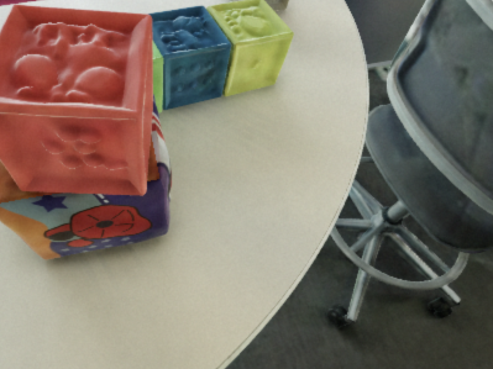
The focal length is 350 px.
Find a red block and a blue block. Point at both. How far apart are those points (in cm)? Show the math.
Red block: pixel (53, 70), depth ~ 12.1 cm
Blue block: pixel (197, 74), depth ~ 28.0 cm
Difference across the image ~ 6.6 cm
Depth difference = 28.0 - 12.1 = 15.9 cm
Straight-line distance = sqrt(difference across the image**2 + depth difference**2) = sqrt(6.6**2 + 15.9**2) = 17.2 cm
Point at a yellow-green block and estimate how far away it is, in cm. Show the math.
Location: (269, 33)
Edges: (246, 0), (262, 87)
Size in pixels = sqrt((262 - 246)**2 + (87 - 0)**2) = 88 px
Actual size ~ 7.5 cm
Depth = focal length * actual size / size in pixels = 350 * 7.5 / 88 = 29.8 cm
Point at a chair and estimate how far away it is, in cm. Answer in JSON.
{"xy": [483, 103], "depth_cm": 60.1}
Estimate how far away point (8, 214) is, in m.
0.153
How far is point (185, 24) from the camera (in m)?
0.271
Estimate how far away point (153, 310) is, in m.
0.205
